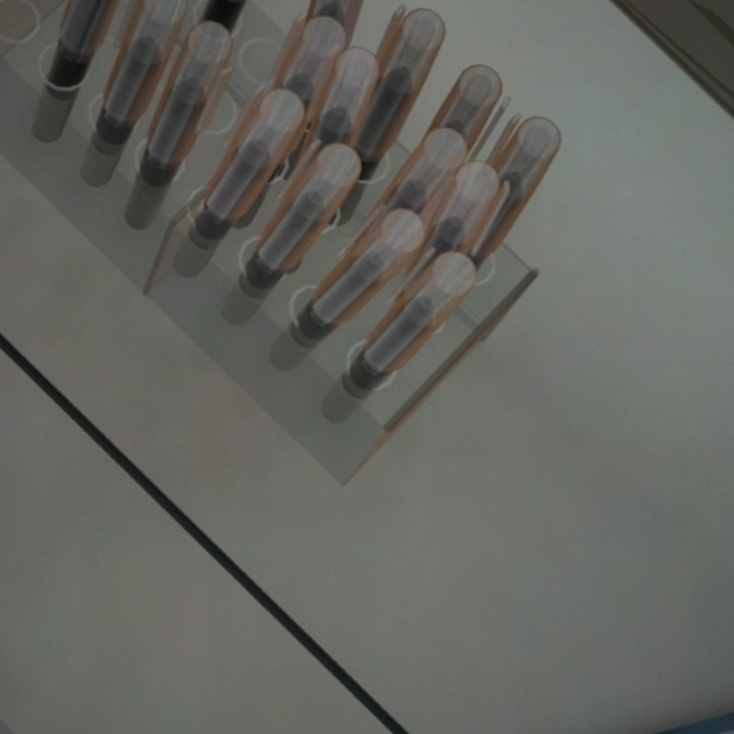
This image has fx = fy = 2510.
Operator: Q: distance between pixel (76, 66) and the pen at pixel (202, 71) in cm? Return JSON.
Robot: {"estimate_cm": 8.4}
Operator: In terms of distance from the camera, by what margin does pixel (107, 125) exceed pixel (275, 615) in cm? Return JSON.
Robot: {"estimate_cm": 21.2}
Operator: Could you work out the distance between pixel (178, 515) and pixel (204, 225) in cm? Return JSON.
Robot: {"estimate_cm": 22.1}
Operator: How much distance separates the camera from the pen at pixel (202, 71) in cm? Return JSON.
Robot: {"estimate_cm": 55.7}
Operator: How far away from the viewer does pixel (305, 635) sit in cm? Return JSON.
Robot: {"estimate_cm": 41.8}
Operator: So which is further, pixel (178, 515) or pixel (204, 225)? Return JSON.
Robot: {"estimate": "pixel (204, 225)"}
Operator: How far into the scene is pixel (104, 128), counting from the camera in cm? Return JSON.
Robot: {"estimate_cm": 63.4}
